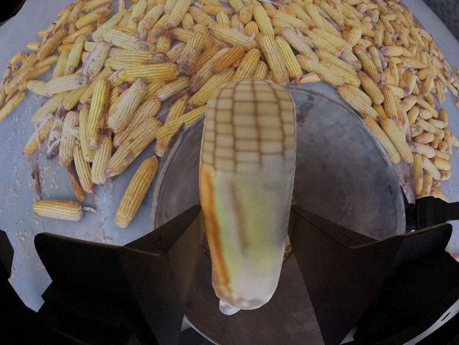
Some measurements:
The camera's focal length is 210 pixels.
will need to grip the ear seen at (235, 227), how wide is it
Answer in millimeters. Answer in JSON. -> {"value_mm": 42}
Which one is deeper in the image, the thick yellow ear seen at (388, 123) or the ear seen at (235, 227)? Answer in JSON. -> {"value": "thick yellow ear"}
